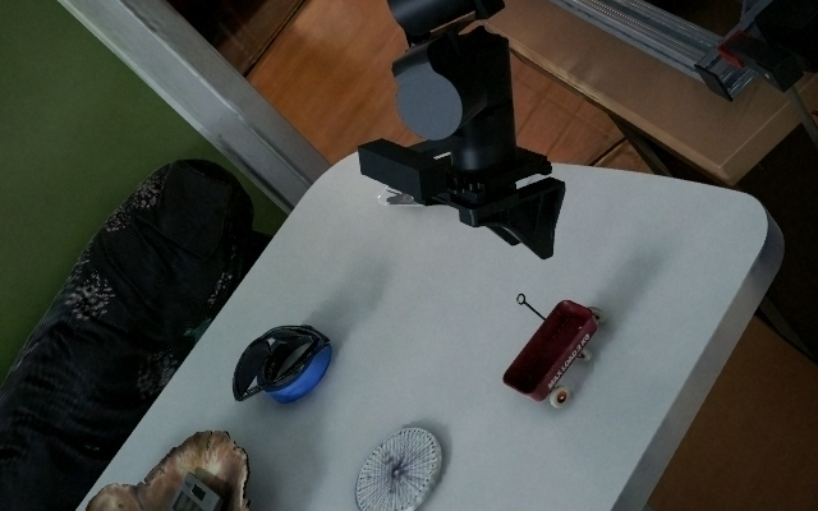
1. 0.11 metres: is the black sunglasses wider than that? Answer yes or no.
No
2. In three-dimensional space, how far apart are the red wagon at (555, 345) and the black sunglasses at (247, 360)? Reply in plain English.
Just about 0.42 metres.
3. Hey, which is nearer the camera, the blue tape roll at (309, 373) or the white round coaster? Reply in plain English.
Going with the white round coaster.
